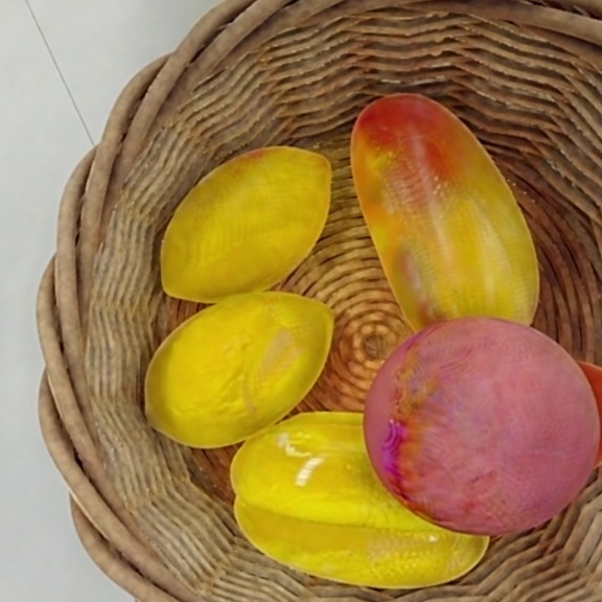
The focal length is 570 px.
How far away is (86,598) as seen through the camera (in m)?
0.250

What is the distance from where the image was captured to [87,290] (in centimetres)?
15.8

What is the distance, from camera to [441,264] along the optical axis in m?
0.184

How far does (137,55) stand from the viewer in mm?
283

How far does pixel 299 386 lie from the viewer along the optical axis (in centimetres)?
20.0

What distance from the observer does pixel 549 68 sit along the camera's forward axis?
17.8 cm

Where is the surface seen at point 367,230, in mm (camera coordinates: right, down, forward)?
(27, -29, 241)

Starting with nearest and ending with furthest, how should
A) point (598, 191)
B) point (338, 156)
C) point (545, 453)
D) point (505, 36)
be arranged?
point (545, 453) < point (505, 36) < point (598, 191) < point (338, 156)

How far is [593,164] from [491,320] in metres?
0.088

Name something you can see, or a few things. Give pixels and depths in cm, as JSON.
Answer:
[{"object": "yellow lemon", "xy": [263, 217], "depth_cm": 19.8}, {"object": "pink peach", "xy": [495, 469], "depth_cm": 13.7}, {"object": "mango", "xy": [465, 229], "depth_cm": 18.4}]

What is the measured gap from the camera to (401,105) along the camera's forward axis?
202 millimetres

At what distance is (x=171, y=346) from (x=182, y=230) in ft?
0.138

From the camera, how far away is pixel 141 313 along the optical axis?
0.777 feet

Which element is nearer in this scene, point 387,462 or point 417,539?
point 387,462

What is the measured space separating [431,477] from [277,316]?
7.9cm

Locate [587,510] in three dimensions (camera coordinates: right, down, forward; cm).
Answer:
(9.7, 7.1, 19.6)

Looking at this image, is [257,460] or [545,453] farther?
[257,460]

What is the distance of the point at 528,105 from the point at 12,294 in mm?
243
